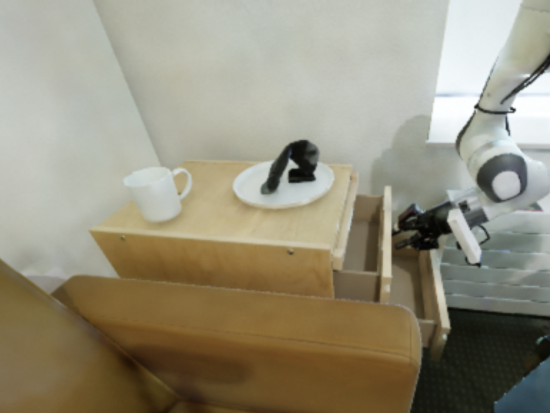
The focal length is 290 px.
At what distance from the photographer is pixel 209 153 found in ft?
3.681

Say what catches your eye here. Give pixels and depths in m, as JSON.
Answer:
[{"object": "white mug", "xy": [155, 185], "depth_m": 0.664}, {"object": "black sock", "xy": [310, 156], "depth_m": 0.752}]

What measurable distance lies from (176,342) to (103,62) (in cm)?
86.9

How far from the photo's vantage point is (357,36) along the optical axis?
774 mm

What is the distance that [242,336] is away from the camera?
1.514ft

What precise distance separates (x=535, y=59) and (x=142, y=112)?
109.7 cm

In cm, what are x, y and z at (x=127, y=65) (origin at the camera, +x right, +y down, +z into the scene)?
(-42.1, -42.2, 105.1)

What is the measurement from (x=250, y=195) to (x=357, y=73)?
0.451 m

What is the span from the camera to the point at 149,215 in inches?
27.50

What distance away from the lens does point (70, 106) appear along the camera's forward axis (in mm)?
921

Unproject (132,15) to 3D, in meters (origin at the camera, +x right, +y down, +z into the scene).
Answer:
(-0.368, -0.522, 0.965)

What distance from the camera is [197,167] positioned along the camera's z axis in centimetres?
97.5

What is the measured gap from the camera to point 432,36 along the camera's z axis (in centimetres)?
71.0

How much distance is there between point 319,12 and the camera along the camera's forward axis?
78.3cm

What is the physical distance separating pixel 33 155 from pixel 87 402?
598 millimetres

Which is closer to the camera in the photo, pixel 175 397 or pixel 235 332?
pixel 235 332

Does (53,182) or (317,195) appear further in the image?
(53,182)

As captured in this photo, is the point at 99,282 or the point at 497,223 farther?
the point at 497,223
